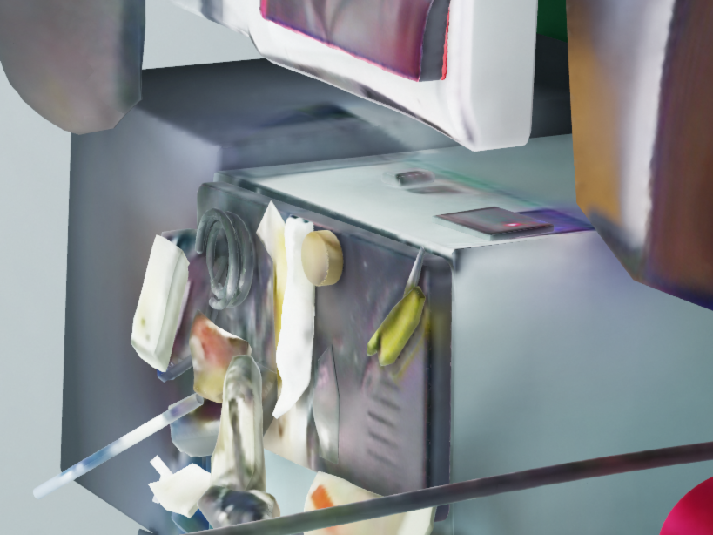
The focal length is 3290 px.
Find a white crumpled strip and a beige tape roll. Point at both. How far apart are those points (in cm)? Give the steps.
White crumpled strip: pixel (294, 345), depth: about 361.1 cm
Beige tape roll: pixel (322, 266), depth: about 354.4 cm
Offset across the image: about 9.4 cm
Depth offset = 361.1 - 354.4 = 6.7 cm
Total distance = sqrt(offset across the image^2 + depth offset^2) = sqrt(9.4^2 + 6.7^2) = 11.5 cm
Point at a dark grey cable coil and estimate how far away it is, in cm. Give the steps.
Location: (241, 266)
Edges: (213, 208), (238, 304)
Size in pixels = sqrt((238 - 213)^2 + (304 - 208)^2) = 99 px
Real size: about 11.3 cm
Distance = focal length * real size / size in pixels = 3290 * 11.3 / 99 = 375.5 cm
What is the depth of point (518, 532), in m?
3.514
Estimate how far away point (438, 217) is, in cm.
354.6
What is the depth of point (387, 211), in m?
3.615
